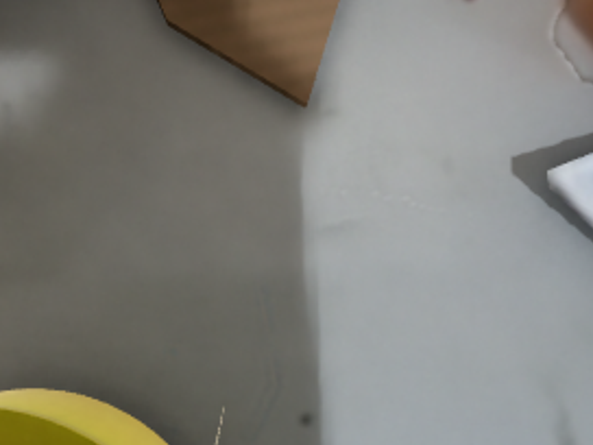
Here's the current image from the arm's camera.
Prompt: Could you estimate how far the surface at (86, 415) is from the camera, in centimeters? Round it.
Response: Around 14 cm.

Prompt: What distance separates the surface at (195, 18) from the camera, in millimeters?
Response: Around 207 mm.

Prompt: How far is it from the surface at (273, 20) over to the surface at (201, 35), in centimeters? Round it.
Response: Around 3 cm.

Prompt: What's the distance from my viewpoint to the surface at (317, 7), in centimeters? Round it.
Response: Around 21 cm.

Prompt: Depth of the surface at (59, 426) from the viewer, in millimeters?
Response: Around 124 mm.

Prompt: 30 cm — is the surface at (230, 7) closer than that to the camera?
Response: Yes.

